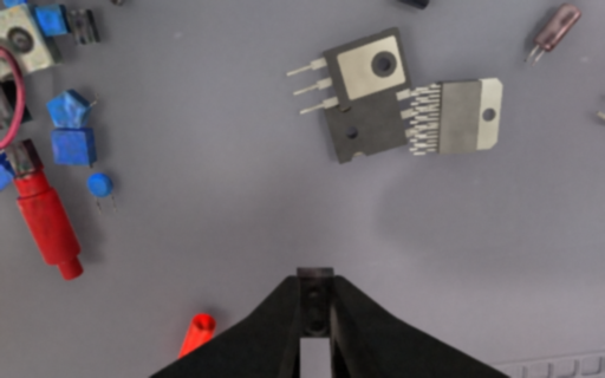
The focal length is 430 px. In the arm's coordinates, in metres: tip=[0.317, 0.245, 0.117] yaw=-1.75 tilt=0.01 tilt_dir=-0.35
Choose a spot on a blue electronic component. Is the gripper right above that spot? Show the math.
Blue electronic component: at (76, 152)
Going straight down, the gripper lands at: (311, 230)
Error right in the picture ≈ -0.067 m
Error up in the picture ≈ 0.028 m
Picture right, in the arm's axes = (cos(yaw), sin(yaw)) = (cos(-1.75), sin(-1.75)) = (-0.178, -0.984)
Picture up, in the arm's axes = (-sin(yaw), cos(yaw)) = (0.984, -0.178)
Move = error right × picture right + error up × picture up = -0.067 × (-0.178, -0.984) + 0.028 × (0.984, -0.178) = (0.039, 0.061) m
Goal = tip + move = (0.317, 0.245) + (0.039, 0.061) = (0.356, 0.306) m
Distance to move = √(0.039² + 0.061²) = 0.072 m
Lined up (within 0.02 m)? 0.072 ≥ 0.02, so no
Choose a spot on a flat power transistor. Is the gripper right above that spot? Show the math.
Flat power transistor: at (351, 86)
Going straight down, the gripper lands at: (311, 230)
Error right in the picture ≈ 0.011 m
Error up in the picture ≈ 0.046 m
Picture right, in the arm's axes = (cos(yaw), sin(yaw)) = (cos(-1.75), sin(-1.75)) = (-0.178, -0.984)
Picture up, in the arm's axes = (-sin(yaw), cos(yaw)) = (0.984, -0.178)
Move = error right × picture right + error up × picture up = 0.011 × (-0.178, -0.984) + 0.046 × (0.984, -0.178) = (0.043, -0.019) m
Goal = tip + move = (0.317, 0.245) + (0.043, -0.019) = (0.360, 0.226) m
Distance to move = √(0.043² + (-0.019)²) = 0.047 m
Lined up (within 0.02 m)? 0.047 ≥ 0.02, so no
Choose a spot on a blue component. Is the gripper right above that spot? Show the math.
Blue component: at (77, 116)
Going straight down, the gripper lands at: (311, 230)
Error right in the picture ≈ -0.065 m
Error up in the picture ≈ 0.038 m
Picture right, in the arm's axes = (cos(yaw), sin(yaw)) = (cos(-1.75), sin(-1.75)) = (-0.178, -0.984)
Picture up, in the arm's axes = (-sin(yaw), cos(yaw)) = (0.984, -0.178)
Move = error right × picture right + error up × picture up = -0.065 × (-0.178, -0.984) + 0.038 × (0.984, -0.178) = (0.049, 0.057) m
Goal = tip + move = (0.317, 0.245) + (0.049, 0.057) = (0.366, 0.302) m
Distance to move = √(0.049² + 0.057²) = 0.075 m
Lined up (within 0.02 m)? 0.075 ≥ 0.02, so no
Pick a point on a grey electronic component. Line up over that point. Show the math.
Grey electronic component: at (476, 93)
Going straight down, the gripper lands at: (311, 230)
Error right in the picture ≈ 0.045 m
Error up in the picture ≈ 0.044 m
Picture right, in the arm's axes = (cos(yaw), sin(yaw)) = (cos(-1.75), sin(-1.75)) = (-0.178, -0.984)
Picture up, in the arm's axes = (-sin(yaw), cos(yaw)) = (0.984, -0.178)
Move = error right × picture right + error up × picture up = 0.045 × (-0.178, -0.984) + 0.044 × (0.984, -0.178) = (0.035, -0.052) m
Goal = tip + move = (0.317, 0.245) + (0.035, -0.052) = (0.352, 0.193) m
Distance to move = √(0.035² + (-0.052)²) = 0.063 m
Lined up before moving (within 0.02 m)? 0.063 ≥ 0.02, so no
